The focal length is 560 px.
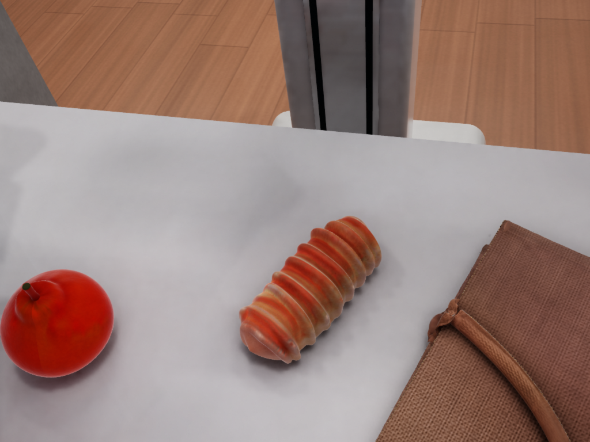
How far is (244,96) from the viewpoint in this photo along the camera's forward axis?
1901 millimetres

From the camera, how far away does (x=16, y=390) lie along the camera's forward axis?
460mm

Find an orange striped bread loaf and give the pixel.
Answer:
(326, 260)

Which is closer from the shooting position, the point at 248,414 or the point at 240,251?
the point at 248,414

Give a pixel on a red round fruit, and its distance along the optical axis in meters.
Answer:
[44, 307], 0.412 meters

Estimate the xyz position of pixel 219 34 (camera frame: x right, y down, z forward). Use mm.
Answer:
(-293, -723, 2173)

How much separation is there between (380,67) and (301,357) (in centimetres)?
50.4

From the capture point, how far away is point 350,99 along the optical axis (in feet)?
2.846

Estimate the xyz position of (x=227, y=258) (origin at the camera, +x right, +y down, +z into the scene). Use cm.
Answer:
(-6.3, 3.5, 52.6)

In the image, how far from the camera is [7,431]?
43.8 cm

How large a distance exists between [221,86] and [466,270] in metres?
1.604

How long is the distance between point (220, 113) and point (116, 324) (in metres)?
1.438

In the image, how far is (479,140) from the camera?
122.3 centimetres

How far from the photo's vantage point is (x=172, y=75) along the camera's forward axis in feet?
6.646

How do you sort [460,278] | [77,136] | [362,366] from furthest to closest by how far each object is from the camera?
1. [77,136]
2. [460,278]
3. [362,366]

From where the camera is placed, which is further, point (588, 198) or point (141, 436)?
point (588, 198)

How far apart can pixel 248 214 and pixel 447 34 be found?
5.573ft

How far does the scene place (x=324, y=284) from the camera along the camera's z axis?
0.442m

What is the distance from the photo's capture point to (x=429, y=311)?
467 millimetres
